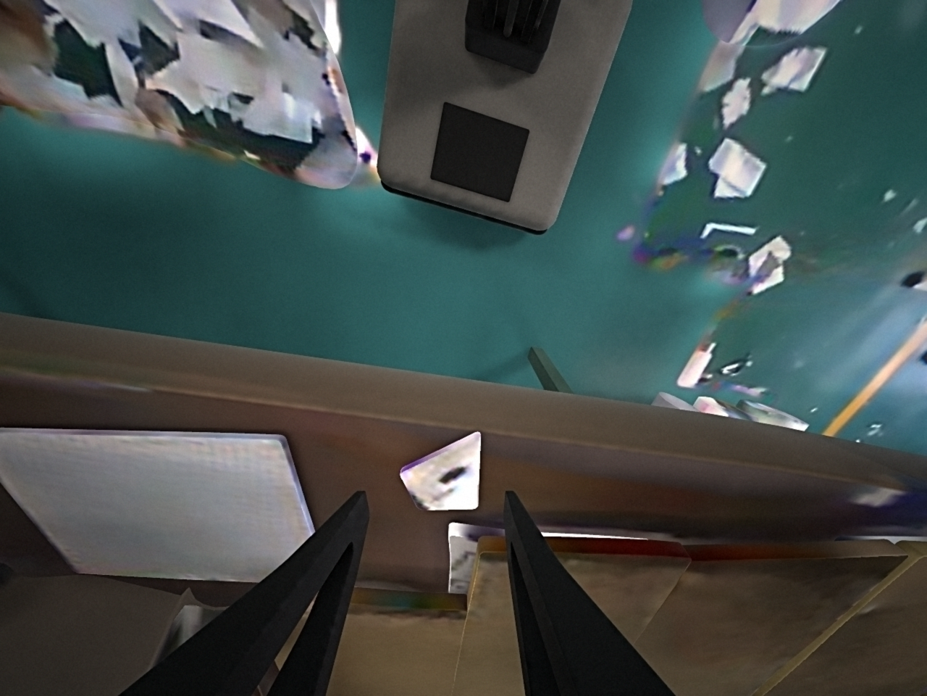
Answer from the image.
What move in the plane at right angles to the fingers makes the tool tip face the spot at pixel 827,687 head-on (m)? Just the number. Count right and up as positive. (+0.246, -0.178)
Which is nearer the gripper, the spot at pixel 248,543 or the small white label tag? small white label tag
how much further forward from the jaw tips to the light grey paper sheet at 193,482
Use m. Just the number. 0.014
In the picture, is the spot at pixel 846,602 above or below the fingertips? below
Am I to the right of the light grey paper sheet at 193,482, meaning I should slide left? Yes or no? yes
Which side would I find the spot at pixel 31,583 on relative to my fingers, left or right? left
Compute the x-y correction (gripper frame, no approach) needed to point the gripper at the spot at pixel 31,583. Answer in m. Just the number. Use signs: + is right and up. (-0.212, -0.074)
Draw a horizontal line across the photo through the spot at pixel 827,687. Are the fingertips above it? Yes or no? yes
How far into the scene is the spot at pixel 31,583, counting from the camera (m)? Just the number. 0.139
